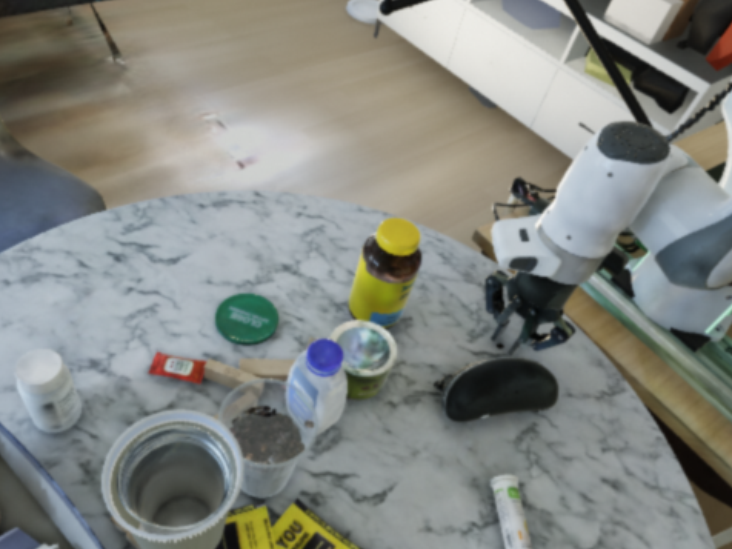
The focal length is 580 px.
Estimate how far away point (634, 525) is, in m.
0.71
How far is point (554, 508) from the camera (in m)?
0.70
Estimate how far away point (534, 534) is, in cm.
67.9
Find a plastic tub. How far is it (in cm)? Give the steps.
Location: (206, 540)
Edge pixels: (106, 460), (228, 507)
Size in the image = √((228 - 106)² + (507 - 460)²) = 131 px
True size ≈ 11.3 cm
Distance from the camera = focal length · true size / size in the image = 580 · 11.3 / 131 = 50.0 cm
